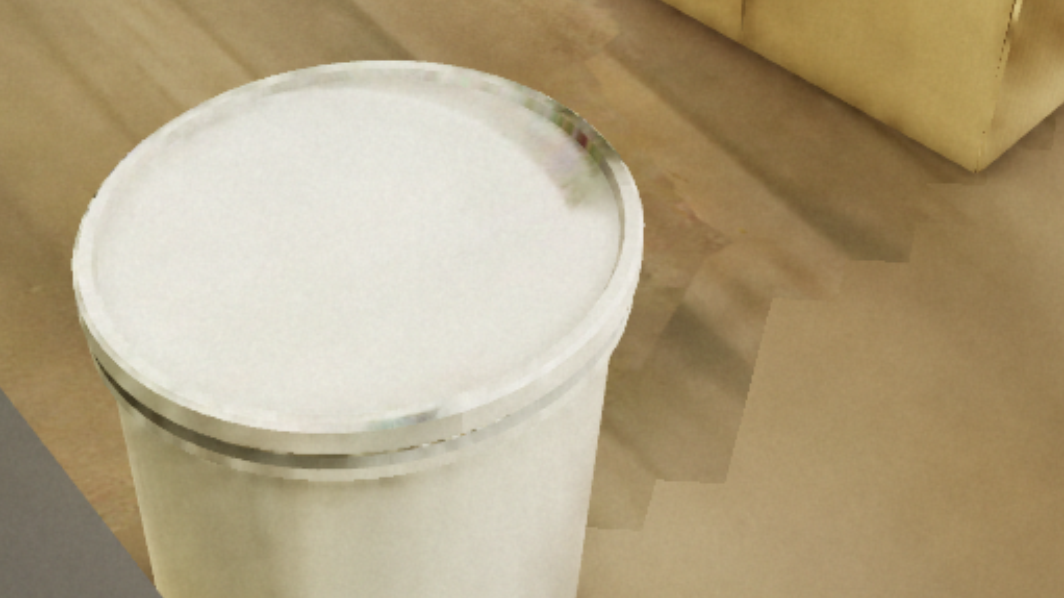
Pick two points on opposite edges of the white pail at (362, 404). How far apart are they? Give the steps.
Physical size: about 19.1 cm
Edge pixels: (131, 471), (624, 329)
Apparent size = sqrt((624 - 131)^2 + (471 - 329)^2) = 513 px
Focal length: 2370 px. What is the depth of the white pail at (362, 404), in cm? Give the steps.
Distance from the camera = focal length * physical size / apparent size = 2370 * 19.1 / 513 = 88.2 cm
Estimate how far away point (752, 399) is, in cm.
110.4
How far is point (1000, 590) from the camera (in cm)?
102.4
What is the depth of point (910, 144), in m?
1.235
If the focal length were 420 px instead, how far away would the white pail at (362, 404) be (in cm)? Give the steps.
Distance from the camera = focal length * physical size / apparent size = 420 * 19.1 / 513 = 15.6 cm
